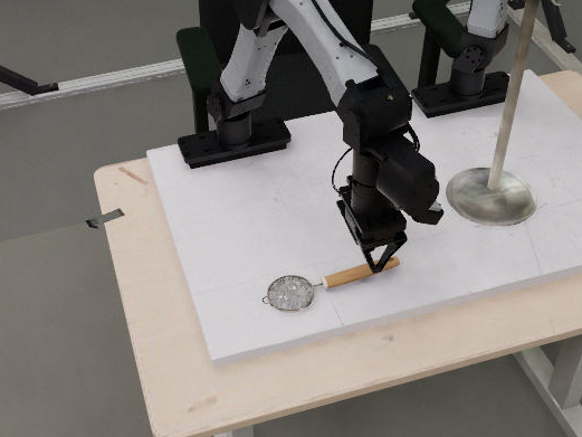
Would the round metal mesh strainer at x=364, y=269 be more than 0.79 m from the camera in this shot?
yes

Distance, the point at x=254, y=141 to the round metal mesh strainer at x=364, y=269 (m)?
0.36 m

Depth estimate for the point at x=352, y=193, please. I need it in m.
1.14 m

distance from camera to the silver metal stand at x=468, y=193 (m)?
1.38 m

